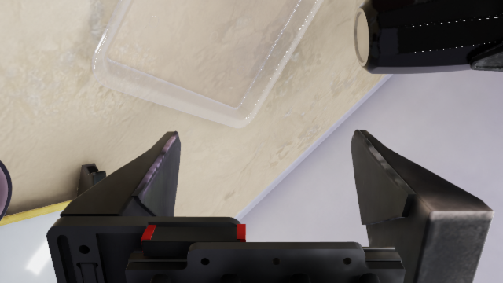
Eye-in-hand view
In the end effector's frame, where vertically is point (x=30, y=218) compared with the gripper's line of pointing?
A. 101 mm up
B. 101 mm down
B. 101 mm down
Say whether the arm needs to shift left or right to align with point (x=30, y=218).
A. left
B. right
A. left
left or right for point (x=34, y=43)
A. right
B. left
B. left
left or right of the gripper, point (x=34, y=101)?
A. left
B. right
A. left
Looking at the wrist camera feed, what's the up/down separation between point (x=34, y=43) and the gripper's pointing line?
A. 44 mm down
B. 44 mm up
B. 44 mm up
how far forward must the claw go to be level with point (x=30, y=218)
A. 444 mm
B. 204 mm
C. 94 mm
C. 94 mm
How far forward until the jaws are level with point (x=34, y=101)?
A. 408 mm
B. 109 mm
C. 169 mm
D. 263 mm
B. 109 mm
